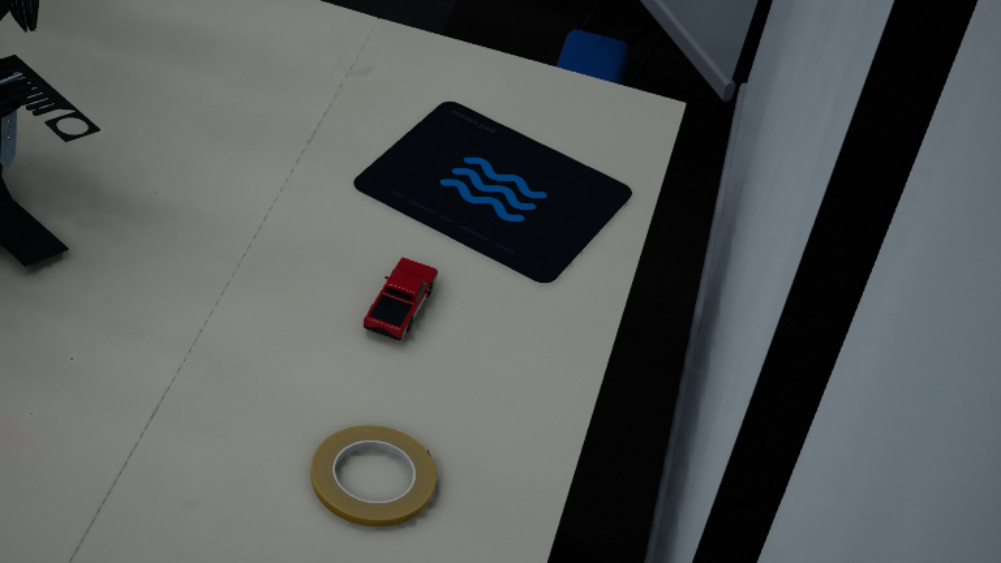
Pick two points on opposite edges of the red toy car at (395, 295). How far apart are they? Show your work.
Real span ≈ 4.3 cm
Edges: (382, 289), (419, 308)
Apparent span = √((419 - 382)² + (308 - 289)²) = 42 px
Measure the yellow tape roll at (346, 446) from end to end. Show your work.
Real span ≈ 11.8 cm
Edges: (310, 475), (436, 475)
Apparent span = 436 - 310 = 126 px
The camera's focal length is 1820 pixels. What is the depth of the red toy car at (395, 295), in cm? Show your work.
Distance from the camera = focal length × real span / apparent span = 1820 × 4.3 / 42 = 186.3 cm
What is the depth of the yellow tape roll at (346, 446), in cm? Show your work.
Distance from the camera = focal length × real span / apparent span = 1820 × 11.8 / 126 = 170.4 cm
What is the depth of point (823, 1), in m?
1.79
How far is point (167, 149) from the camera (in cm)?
201.0
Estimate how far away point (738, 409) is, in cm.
153.3
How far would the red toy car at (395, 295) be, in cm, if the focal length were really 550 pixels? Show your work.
Distance from the camera = focal length × real span / apparent span = 550 × 4.3 / 42 = 56.3 cm
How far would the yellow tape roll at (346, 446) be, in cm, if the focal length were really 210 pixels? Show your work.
Distance from the camera = focal length × real span / apparent span = 210 × 11.8 / 126 = 19.7 cm
